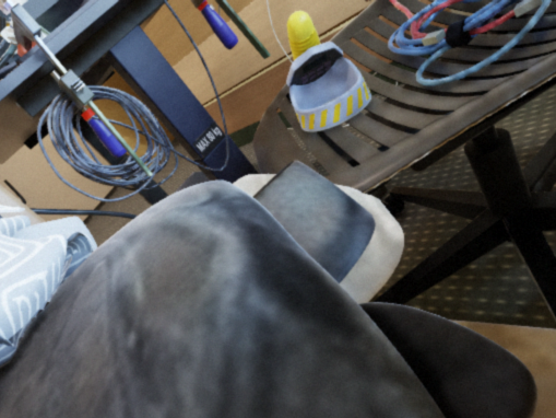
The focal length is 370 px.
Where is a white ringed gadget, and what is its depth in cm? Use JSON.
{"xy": [319, 90], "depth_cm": 47.2}
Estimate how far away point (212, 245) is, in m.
0.134
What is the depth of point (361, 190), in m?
0.288
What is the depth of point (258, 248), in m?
0.127
